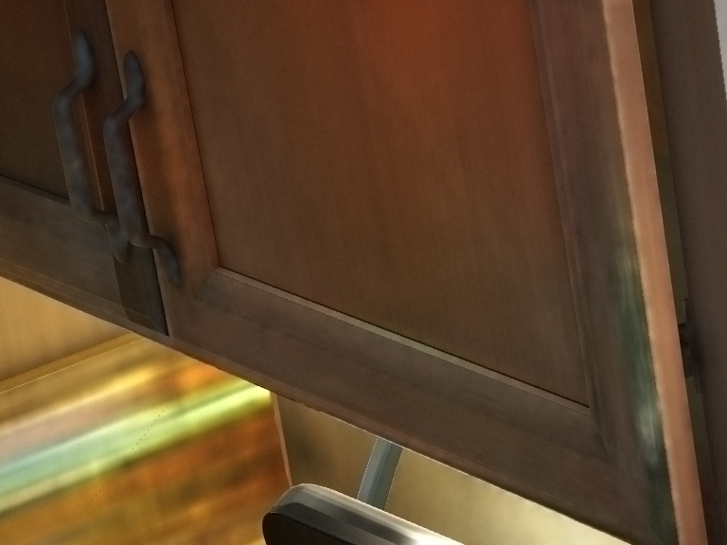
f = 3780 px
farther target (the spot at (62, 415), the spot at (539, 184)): the spot at (62, 415)
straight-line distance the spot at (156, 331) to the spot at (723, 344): 0.46 m
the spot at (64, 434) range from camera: 2.48 m
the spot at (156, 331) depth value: 2.00 m
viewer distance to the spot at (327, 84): 1.78 m
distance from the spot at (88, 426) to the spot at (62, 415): 0.02 m
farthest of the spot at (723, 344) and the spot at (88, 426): the spot at (88, 426)
